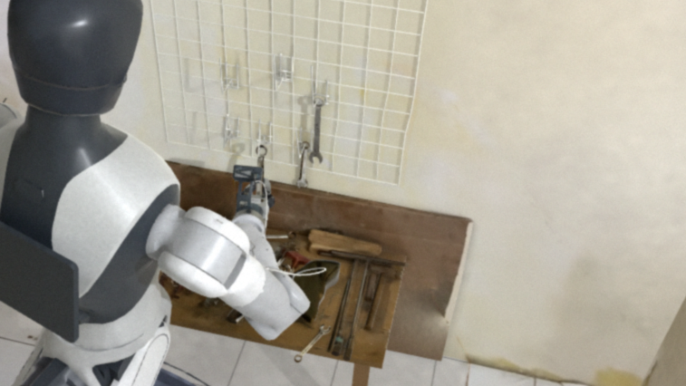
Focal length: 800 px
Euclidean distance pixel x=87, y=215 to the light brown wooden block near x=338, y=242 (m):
1.0
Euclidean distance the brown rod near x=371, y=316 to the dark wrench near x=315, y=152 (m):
0.4
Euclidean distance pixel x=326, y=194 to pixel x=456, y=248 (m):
0.4
